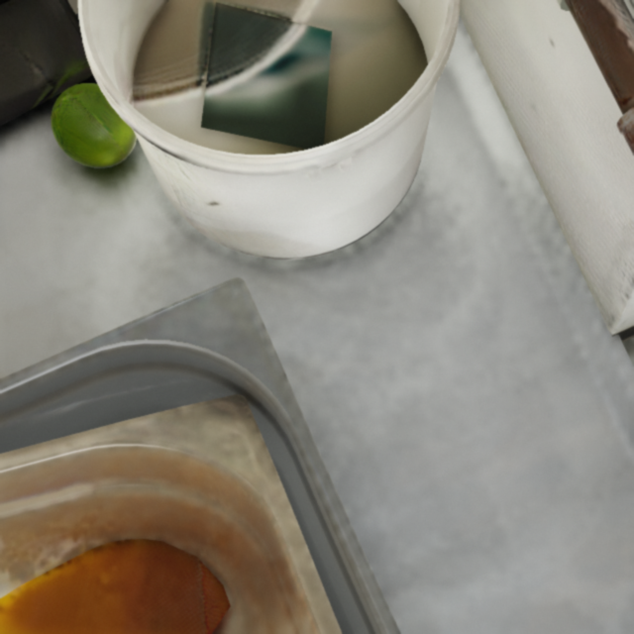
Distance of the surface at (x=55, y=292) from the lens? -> 98.0 cm
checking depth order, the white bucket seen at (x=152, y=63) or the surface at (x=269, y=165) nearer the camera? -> the surface at (x=269, y=165)
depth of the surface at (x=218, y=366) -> 87.1 cm
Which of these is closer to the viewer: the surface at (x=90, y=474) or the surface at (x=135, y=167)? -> the surface at (x=90, y=474)
